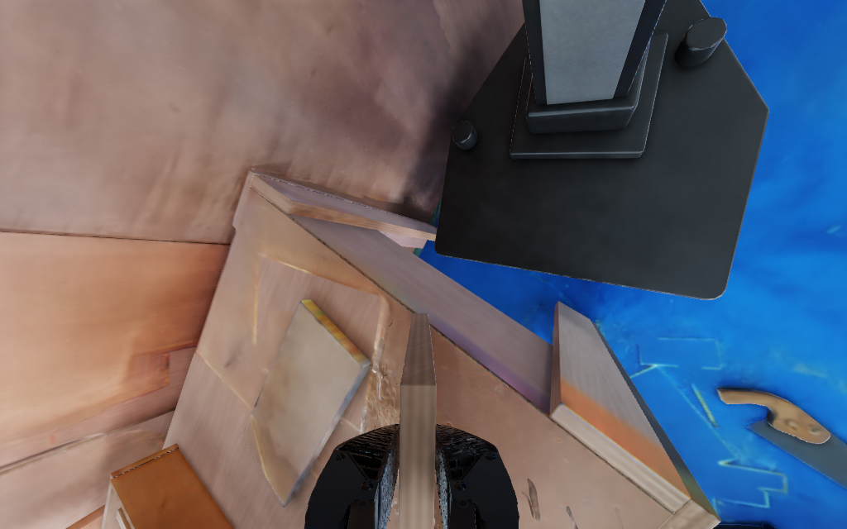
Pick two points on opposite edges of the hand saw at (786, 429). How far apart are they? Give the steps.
True span: about 11.0 cm
Edges: (777, 446), (800, 408)
Apparent span = sqrt((800 - 777)^2 + (446 - 408)^2) = 44 px
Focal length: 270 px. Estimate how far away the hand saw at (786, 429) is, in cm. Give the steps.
Depth = focal length * true span / apparent span = 270 * 11.0 / 44 = 67.5 cm
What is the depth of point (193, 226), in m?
0.43
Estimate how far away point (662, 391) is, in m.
0.75
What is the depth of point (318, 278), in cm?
36.4
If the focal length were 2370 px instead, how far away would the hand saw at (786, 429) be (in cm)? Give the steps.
Depth = focal length * true span / apparent span = 2370 * 11.0 / 44 = 592.5 cm
